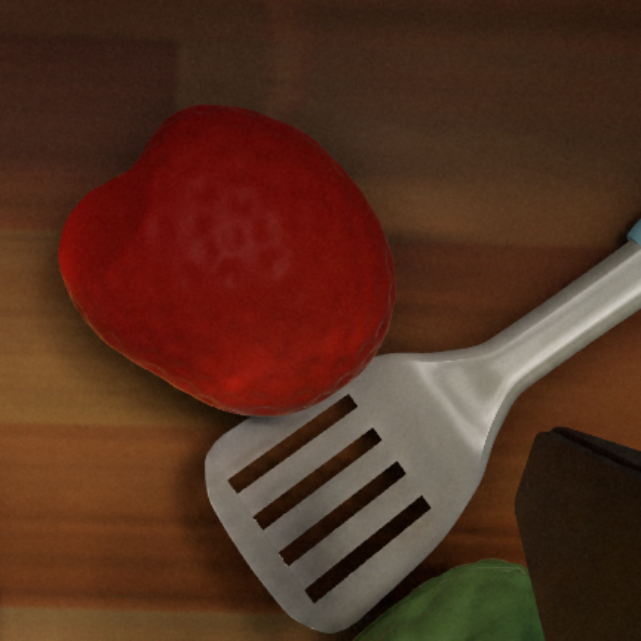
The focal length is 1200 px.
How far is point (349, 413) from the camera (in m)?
0.180
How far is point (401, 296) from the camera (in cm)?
18.8
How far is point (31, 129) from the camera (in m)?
0.186
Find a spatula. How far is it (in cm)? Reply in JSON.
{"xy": [445, 429], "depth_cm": 18.3}
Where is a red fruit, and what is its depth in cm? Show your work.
Pixel: (236, 297)
Edge pixels: (135, 161), (346, 385)
Size in pixels = sqrt((346 - 135)^2 + (385 - 161)^2) = 308 px
Real size: about 4.0 cm
Depth = focal length * real size / size in pixels = 1200 * 4.0 / 308 = 15.6 cm
